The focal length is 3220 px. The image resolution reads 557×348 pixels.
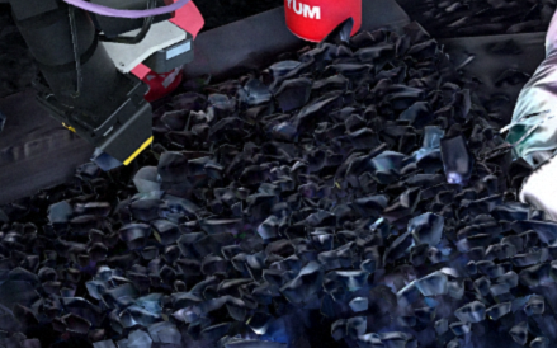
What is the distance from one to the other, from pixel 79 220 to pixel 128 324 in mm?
148

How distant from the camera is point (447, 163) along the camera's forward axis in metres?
2.860

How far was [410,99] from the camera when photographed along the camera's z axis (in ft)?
9.888

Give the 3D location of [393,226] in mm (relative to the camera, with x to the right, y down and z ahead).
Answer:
(102, 46, 2834)

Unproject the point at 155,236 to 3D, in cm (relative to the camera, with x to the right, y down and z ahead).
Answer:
(-11.2, 5.7, 293.5)

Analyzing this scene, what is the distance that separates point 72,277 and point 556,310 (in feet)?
1.490

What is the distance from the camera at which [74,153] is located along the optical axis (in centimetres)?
304.6

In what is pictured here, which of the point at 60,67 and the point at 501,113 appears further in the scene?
the point at 501,113

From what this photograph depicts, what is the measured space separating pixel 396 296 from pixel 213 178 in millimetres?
254

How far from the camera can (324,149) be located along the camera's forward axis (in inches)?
116.46

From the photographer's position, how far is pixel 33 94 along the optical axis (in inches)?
121.01

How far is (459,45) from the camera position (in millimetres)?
3198

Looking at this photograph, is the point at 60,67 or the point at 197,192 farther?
the point at 197,192

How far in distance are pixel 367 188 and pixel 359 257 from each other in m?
0.123

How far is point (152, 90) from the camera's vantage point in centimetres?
304.2

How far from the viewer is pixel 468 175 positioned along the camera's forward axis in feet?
9.343

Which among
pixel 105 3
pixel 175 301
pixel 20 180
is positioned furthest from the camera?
pixel 20 180

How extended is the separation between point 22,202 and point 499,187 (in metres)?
0.461

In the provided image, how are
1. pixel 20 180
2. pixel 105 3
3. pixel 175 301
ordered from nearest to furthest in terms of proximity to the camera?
pixel 105 3 → pixel 175 301 → pixel 20 180

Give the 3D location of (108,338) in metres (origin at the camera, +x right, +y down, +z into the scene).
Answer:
(-0.152, 0.147, 2.872)

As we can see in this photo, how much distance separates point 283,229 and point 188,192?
0.423 feet

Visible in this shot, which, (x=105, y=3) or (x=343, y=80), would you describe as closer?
(x=105, y=3)

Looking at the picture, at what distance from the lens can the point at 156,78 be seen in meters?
3.031
